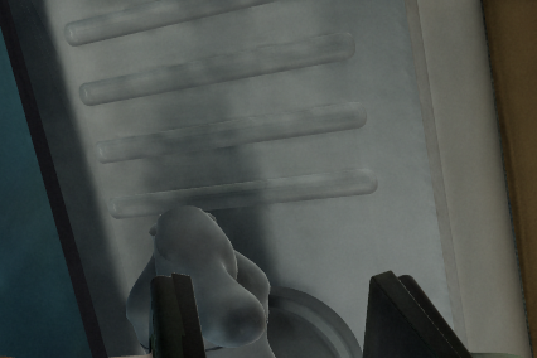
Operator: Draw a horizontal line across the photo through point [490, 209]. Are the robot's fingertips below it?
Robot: yes
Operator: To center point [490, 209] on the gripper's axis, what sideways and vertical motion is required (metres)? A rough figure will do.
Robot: 0.10 right; 0.03 down
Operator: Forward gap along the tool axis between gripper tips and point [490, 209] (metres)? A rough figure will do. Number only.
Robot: 0.14
